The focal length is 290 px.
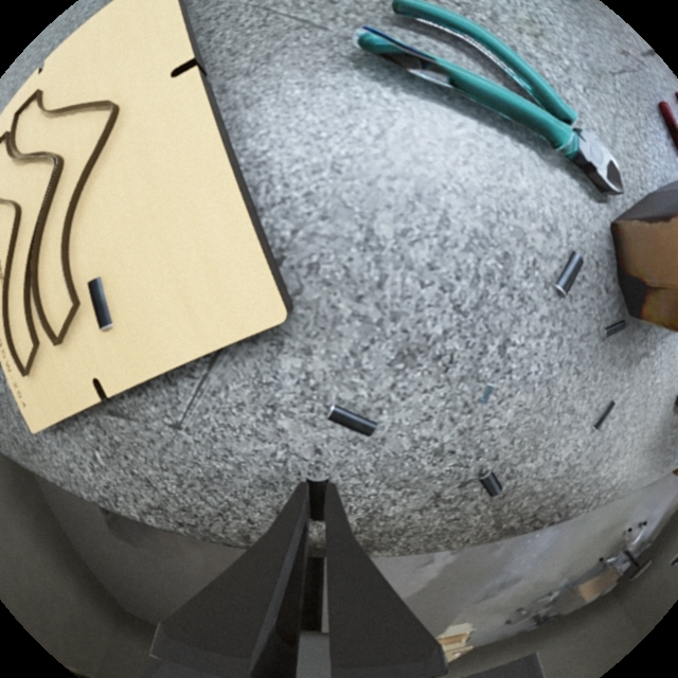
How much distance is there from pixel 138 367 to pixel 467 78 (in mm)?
198

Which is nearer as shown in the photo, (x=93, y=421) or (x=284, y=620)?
(x=284, y=620)

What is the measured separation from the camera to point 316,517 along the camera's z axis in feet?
0.338

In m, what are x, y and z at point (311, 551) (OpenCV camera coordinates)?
(-0.019, 0.147, 0.167)

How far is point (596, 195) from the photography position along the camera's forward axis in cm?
10.9

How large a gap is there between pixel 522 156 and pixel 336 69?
10.1 centimetres

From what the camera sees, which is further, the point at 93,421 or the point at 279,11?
the point at 93,421

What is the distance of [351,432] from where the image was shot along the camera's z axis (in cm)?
14.1

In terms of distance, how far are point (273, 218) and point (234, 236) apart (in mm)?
23

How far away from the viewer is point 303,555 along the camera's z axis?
81mm

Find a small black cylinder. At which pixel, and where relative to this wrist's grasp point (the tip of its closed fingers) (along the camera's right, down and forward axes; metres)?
(350, 421), offset (0.013, -0.020, 0.034)

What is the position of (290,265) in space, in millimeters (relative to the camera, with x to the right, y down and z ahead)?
(-21, -31, 122)

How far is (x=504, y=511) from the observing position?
160 mm

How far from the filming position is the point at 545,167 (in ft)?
0.355

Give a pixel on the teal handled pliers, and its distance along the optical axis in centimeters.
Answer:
(527, 114), 8.9 centimeters

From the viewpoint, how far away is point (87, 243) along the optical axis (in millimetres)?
100

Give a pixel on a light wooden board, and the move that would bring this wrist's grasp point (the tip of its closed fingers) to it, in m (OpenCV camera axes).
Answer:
(120, 202), offset (-0.089, -0.119, -0.007)

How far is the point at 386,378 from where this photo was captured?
0.134 meters

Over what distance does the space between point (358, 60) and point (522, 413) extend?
0.204 m

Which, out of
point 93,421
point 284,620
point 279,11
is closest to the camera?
point 284,620
